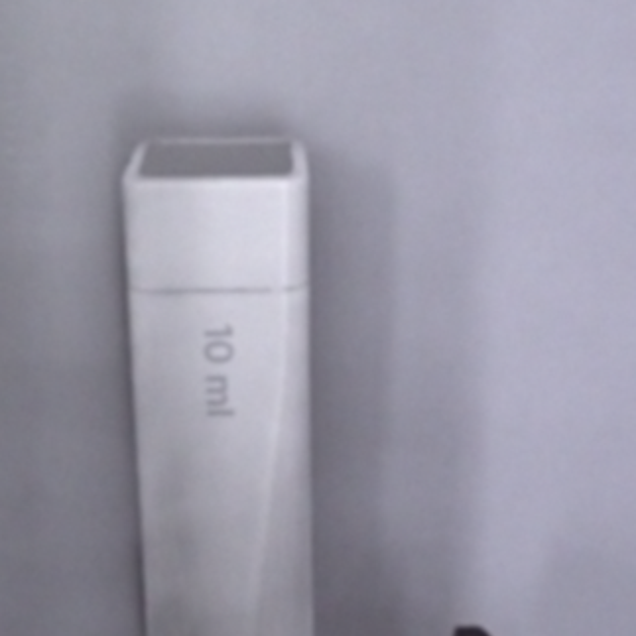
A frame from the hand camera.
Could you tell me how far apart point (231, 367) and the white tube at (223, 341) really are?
Around 0.3cm

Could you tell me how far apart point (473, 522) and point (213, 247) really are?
Around 6.1cm

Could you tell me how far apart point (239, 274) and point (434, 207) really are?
Around 3.1cm

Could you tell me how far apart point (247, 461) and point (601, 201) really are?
Around 5.3cm

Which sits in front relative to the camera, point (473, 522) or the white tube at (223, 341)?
The white tube at (223, 341)

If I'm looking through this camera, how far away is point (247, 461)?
Around 12.7cm

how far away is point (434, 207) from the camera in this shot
Around 13.7cm

